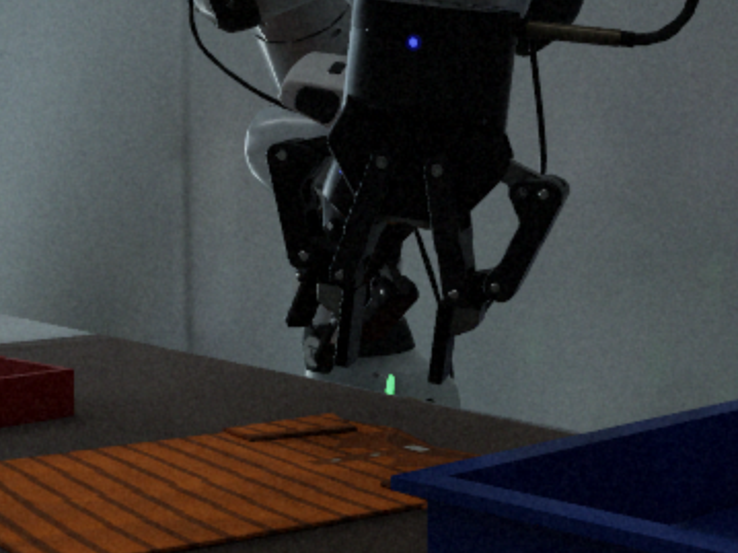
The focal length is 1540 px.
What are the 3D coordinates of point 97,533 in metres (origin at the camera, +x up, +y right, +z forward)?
(-0.161, -0.170, 0.964)

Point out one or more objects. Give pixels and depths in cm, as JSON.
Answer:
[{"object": "polo shirt", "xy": [163, 482], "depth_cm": 110.4}]

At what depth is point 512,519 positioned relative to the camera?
779 mm

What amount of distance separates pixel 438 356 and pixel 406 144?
9.8 cm

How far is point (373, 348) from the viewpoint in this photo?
169.7 centimetres

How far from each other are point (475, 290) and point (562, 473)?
0.245 m

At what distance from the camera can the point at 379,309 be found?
3.504ft

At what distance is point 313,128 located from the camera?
1.691 metres

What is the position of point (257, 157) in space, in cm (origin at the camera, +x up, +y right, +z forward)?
(13.4, -12.5, 172.4)

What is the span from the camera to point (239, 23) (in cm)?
142.9

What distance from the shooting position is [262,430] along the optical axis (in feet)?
4.163

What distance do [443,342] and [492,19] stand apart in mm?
148

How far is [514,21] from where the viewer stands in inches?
26.66

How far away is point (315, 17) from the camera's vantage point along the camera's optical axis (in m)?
1.545
